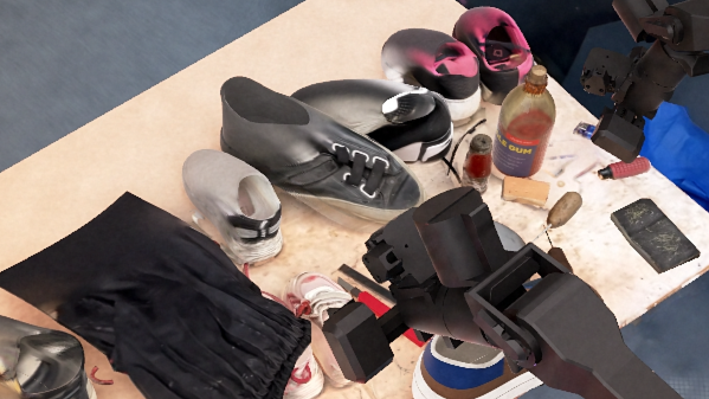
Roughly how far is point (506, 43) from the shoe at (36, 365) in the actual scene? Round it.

Approx. 0.8 m

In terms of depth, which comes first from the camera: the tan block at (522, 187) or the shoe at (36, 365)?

The shoe

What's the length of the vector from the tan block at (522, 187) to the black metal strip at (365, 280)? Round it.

Approx. 0.3 m

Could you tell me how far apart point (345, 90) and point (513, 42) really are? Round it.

Approx. 0.3 m

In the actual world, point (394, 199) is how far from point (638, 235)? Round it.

Approx. 0.3 m

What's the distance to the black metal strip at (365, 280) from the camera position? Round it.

Approx. 1.5 m

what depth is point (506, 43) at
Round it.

Approx. 1.7 m

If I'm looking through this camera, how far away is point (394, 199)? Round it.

Approx. 1.5 m

